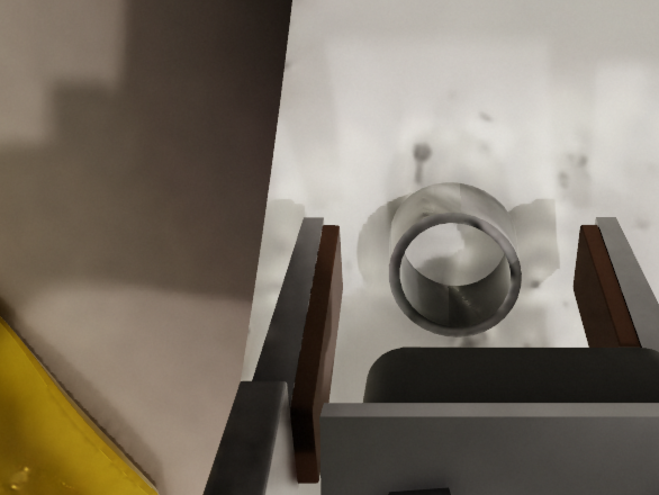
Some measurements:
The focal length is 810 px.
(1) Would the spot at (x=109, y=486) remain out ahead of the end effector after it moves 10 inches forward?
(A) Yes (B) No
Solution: (B)
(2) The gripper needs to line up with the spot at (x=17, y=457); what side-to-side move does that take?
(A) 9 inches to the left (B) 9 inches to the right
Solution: (A)
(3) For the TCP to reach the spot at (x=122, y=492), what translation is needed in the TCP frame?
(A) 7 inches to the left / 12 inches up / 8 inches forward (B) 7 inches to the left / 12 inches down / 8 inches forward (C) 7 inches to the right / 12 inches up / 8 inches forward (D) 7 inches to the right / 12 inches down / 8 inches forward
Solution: (B)
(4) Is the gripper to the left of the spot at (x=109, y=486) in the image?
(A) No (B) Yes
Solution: (A)
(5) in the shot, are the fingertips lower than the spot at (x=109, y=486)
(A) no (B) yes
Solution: (A)
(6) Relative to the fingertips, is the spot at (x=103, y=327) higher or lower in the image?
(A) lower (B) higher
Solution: (A)
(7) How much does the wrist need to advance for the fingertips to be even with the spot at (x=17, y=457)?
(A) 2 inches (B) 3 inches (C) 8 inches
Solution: (C)
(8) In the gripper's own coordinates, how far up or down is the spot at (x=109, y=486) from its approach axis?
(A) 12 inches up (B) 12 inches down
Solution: (B)
